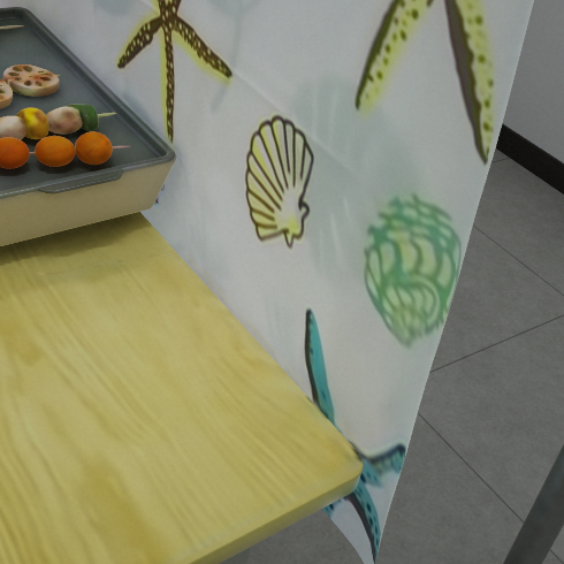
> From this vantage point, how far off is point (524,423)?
approx. 174 centimetres
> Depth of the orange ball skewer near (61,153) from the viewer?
approx. 73 centimetres
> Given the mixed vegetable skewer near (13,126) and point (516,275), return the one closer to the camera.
the mixed vegetable skewer near (13,126)
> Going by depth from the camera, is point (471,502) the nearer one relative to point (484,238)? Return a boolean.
true
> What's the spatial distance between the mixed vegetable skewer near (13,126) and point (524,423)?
approx. 130 centimetres
